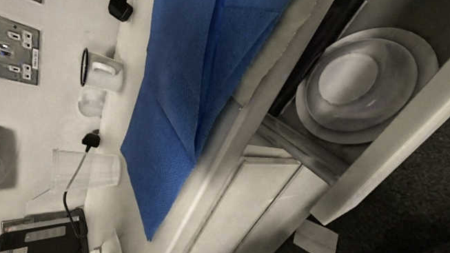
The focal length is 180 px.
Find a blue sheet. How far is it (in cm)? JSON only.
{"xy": [233, 7], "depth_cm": 17.9}
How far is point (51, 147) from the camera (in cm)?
63.1
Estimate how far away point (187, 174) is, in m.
0.232
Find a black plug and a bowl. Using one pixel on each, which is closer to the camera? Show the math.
Black plug: pixel (118, 9), depth ≈ 43.6 cm
Bowl: pixel (366, 88), depth ≈ 22.9 cm
Comparison: 22.9 < 43.6
Answer: bowl
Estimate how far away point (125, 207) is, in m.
0.422
